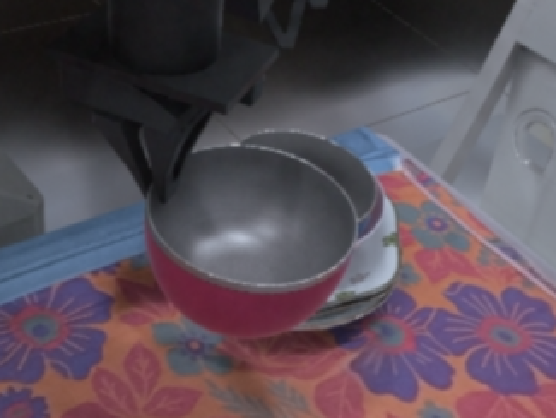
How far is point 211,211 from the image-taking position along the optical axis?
0.539 m

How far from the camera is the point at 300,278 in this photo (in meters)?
0.519

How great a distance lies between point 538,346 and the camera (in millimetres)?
709

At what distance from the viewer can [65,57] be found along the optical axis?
16.87 inches

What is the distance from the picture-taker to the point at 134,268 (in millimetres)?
710

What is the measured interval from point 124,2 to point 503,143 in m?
0.636

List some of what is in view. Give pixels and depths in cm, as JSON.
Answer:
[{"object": "steel bowl", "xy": [295, 244], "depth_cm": 53.6}]

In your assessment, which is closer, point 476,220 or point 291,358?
point 291,358

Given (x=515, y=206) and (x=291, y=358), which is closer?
(x=291, y=358)

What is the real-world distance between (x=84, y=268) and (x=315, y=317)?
19.7 cm

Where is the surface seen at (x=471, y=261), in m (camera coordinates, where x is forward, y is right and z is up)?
(0.778, 0.177, -0.048)

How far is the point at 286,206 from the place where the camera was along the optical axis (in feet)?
1.780

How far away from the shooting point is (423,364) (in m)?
0.679

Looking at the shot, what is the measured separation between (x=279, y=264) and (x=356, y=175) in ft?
0.653

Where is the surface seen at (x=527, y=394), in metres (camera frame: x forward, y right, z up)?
(0.669, 0.198, -0.147)

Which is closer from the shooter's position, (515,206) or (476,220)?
(476,220)

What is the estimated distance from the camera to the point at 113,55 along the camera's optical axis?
0.428 meters

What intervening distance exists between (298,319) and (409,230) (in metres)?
0.348
